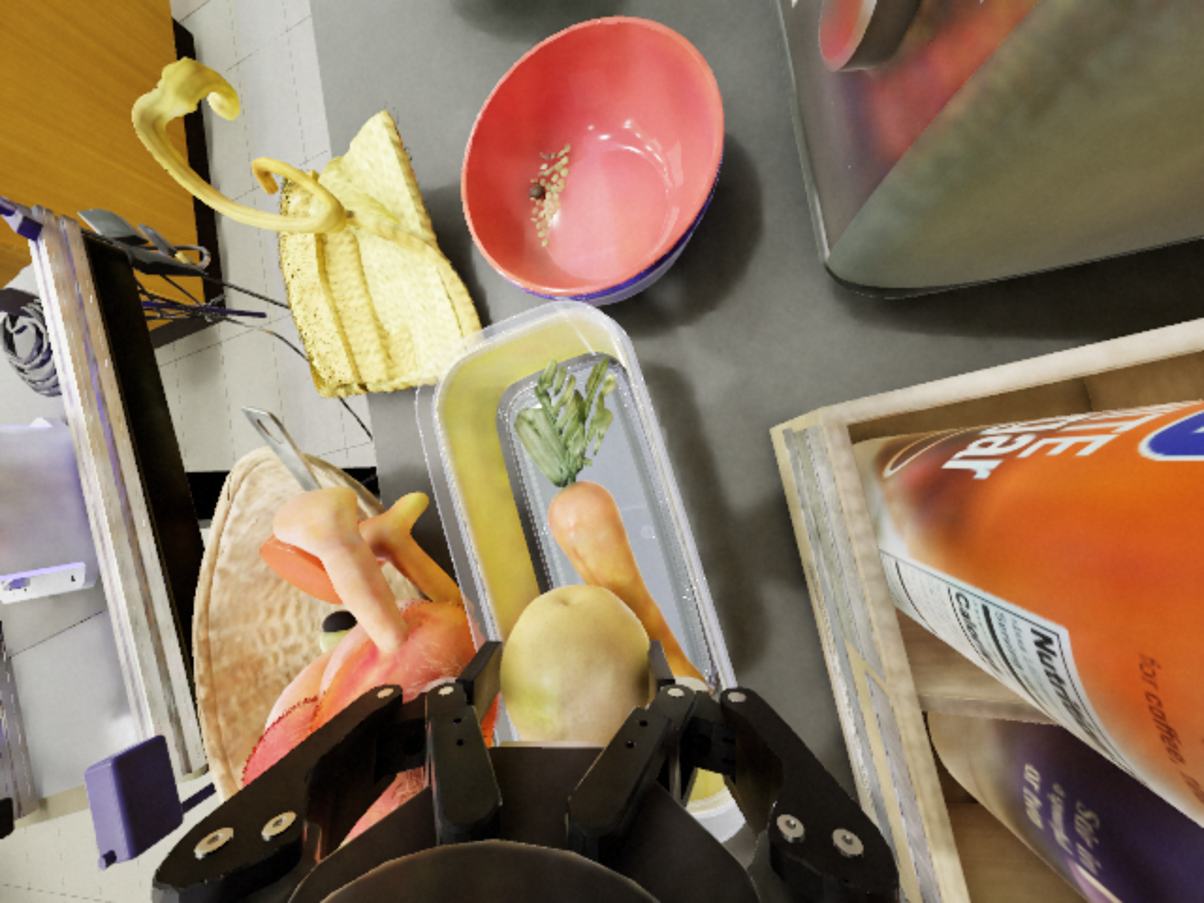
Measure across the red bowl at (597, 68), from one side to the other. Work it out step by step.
True size ≈ 13.1 cm
Opposite edges: (493, 89), (691, 222)
Apparent size = √((691 − 493)² + (222 − 89)²) = 239 px
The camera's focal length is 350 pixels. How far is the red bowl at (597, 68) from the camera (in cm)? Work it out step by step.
Distance from the camera = focal length × true size / apparent size = 350 × 13.1 / 239 = 19.2 cm
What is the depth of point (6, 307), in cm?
36.2
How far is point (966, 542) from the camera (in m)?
0.081
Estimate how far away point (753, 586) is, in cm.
20.4
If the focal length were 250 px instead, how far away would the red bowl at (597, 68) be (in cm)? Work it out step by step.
Distance from the camera = focal length × true size / apparent size = 250 × 13.1 / 239 = 13.7 cm
